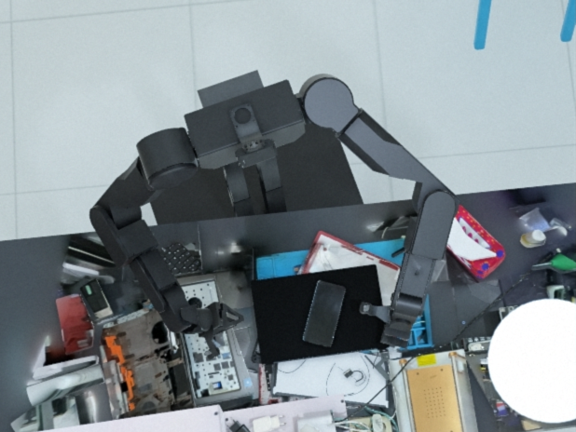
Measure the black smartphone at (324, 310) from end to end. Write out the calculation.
Actual size ≈ 17.0 cm
Endpoints: (316, 344), (331, 283)
Size in the image = √((331 - 316)² + (344 - 283)²) = 63 px
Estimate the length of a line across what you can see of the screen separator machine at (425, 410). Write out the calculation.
Actual size ≈ 19.7 cm
Endpoints: (396, 415), (473, 403)
Size in the image = √((473 - 396)² + (415 - 403)²) = 78 px
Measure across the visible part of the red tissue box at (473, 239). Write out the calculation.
Actual size ≈ 10.6 cm
Endpoints: (456, 257), (484, 229)
Size in the image = √((484 - 456)² + (257 - 229)²) = 40 px
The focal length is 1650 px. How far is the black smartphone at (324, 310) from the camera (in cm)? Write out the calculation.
Depth = focal length × actual size / size in the image = 1650 × 17.0 / 63 = 445.2 cm
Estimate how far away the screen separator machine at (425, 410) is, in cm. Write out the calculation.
Depth = focal length × actual size / size in the image = 1650 × 19.7 / 78 = 416.7 cm
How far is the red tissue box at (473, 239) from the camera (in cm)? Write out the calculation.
Depth = focal length × actual size / size in the image = 1650 × 10.6 / 40 = 437.2 cm
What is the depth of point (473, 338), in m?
4.302
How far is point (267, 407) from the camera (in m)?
4.214
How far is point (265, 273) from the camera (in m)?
4.420
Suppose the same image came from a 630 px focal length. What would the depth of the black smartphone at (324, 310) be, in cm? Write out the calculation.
Depth = focal length × actual size / size in the image = 630 × 17.0 / 63 = 170.0 cm
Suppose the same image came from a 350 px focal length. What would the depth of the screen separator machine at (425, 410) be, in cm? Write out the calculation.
Depth = focal length × actual size / size in the image = 350 × 19.7 / 78 = 88.4 cm
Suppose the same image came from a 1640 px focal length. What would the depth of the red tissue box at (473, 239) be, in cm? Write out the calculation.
Depth = focal length × actual size / size in the image = 1640 × 10.6 / 40 = 434.6 cm
